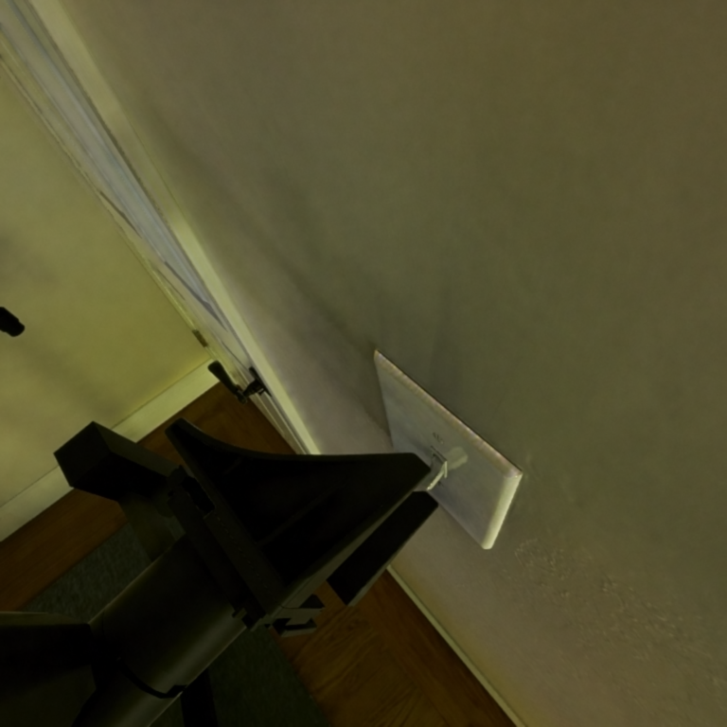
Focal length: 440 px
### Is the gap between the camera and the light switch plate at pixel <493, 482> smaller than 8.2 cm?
nope

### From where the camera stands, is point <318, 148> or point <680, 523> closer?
point <680, 523>

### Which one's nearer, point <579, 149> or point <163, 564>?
point <579, 149>

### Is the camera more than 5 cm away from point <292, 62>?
yep

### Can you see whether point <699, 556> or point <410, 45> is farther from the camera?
point <699, 556>

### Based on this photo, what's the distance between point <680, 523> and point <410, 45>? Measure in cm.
~12.3 cm

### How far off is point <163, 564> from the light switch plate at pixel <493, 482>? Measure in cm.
~16.3 cm

